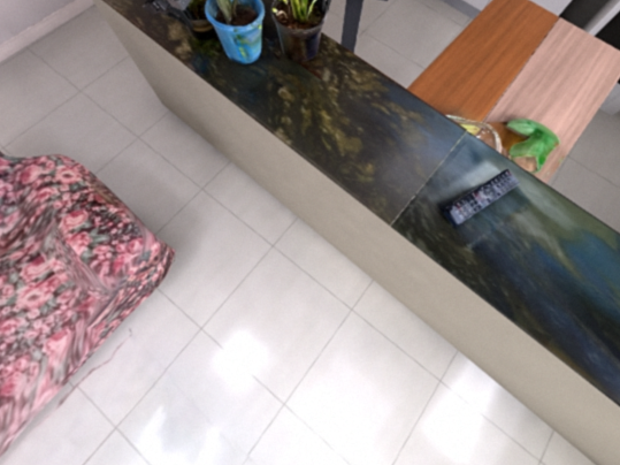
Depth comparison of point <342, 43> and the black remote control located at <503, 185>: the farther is point <342, 43>.
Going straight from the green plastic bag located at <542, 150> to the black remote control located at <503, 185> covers 47cm.
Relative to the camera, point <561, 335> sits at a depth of 61cm.
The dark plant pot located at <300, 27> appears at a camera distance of 72cm.
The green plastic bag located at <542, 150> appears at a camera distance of 96cm.
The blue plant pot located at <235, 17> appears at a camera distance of 73cm.
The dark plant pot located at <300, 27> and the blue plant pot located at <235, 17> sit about 17cm from each other.
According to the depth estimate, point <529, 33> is 115cm from the camera.
